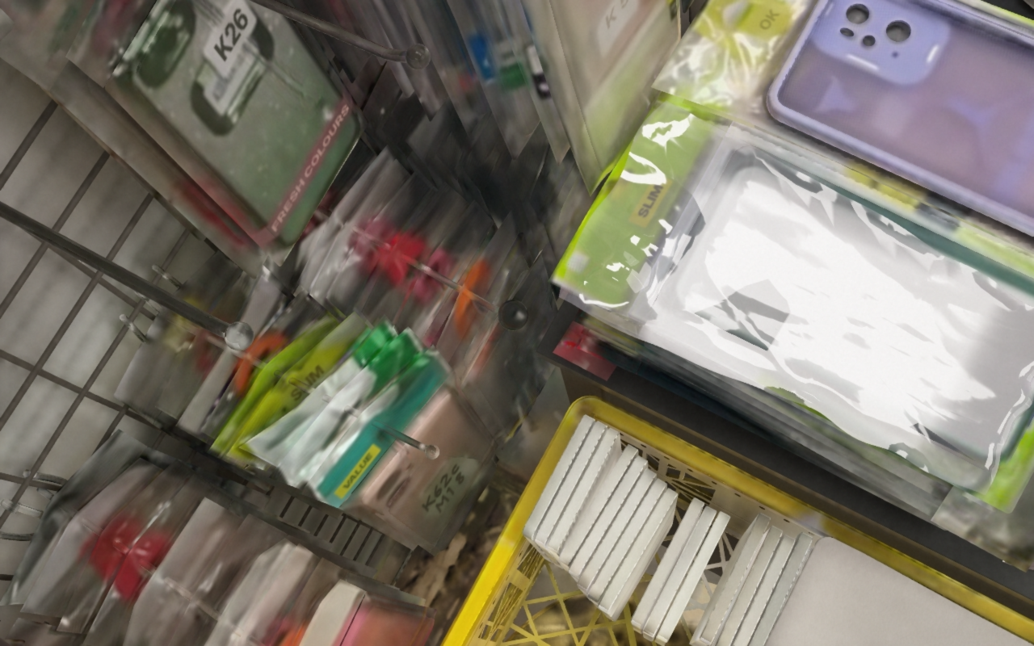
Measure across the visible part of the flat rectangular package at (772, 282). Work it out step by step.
Physical size ≈ 20.1 cm
Edges: (606, 196), (1022, 413)
Size in pixels = √((1022 − 606)² + (413 − 196)²) = 469 px
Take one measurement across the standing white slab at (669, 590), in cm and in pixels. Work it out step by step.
Physical size ≈ 7.6 cm
Edges: (646, 638), (712, 508)
Size in pixels = √((712 − 646)² + (638 − 508)²) = 146 px
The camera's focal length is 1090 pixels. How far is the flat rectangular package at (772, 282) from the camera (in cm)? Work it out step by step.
Distance = focal length × physical size / size in pixels = 1090 × 20.1 / 469 = 46.7 cm
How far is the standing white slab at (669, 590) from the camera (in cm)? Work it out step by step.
Distance = focal length × physical size / size in pixels = 1090 × 7.6 / 146 = 56.7 cm
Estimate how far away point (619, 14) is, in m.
0.47
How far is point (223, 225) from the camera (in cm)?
52.3
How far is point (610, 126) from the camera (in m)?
0.51
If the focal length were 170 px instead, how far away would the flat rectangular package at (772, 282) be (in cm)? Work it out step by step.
Distance = focal length × physical size / size in pixels = 170 × 20.1 / 469 = 7.3 cm
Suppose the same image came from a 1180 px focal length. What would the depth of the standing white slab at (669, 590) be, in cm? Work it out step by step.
Distance = focal length × physical size / size in pixels = 1180 × 7.6 / 146 = 61.4 cm
